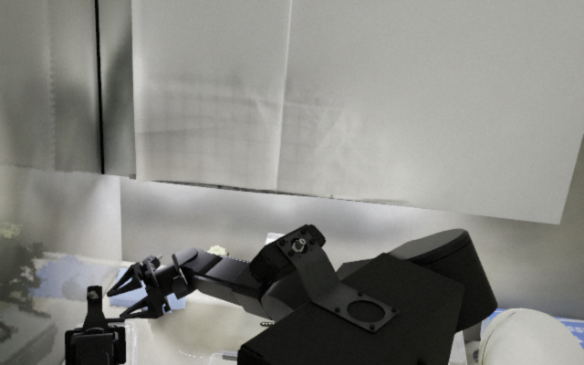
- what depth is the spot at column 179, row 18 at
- 1.32m
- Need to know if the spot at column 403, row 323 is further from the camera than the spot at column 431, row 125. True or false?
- false
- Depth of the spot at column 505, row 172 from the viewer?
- 1.39m
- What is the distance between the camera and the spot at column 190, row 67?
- 1.36m
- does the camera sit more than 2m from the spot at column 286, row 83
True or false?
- false
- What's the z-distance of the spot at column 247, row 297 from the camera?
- 1.22m
